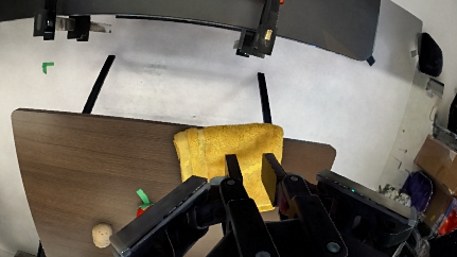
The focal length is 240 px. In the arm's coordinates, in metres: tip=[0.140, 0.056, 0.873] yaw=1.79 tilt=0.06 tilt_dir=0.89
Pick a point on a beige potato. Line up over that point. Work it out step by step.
Beige potato: pixel (101, 229)
Spot straight below the gripper: (201, 63)
Offset right in the picture: about -0.236 m
Offset up in the picture: about -0.240 m
Picture right, in the arm's axes = (cos(yaw), sin(yaw)) = (cos(1.79), sin(1.79)) = (-0.217, 0.976)
Picture up, in the arm's axes = (-sin(yaw), cos(yaw)) = (-0.976, -0.217)
Move = offset right * picture right + offset up * picture up = -0.236 * (-0.217, 0.976) + (-0.240) * (-0.976, -0.217) = (0.285, -0.178) m
Goal = tip + move = (0.140, 0.056) + (0.285, -0.178) = (0.425, -0.122) m
Length of the move = sqrt(0.285^2 + (-0.178)^2) = 0.336 m
Lined up already (within 0.02 m)? 0.336 >= 0.02, so no
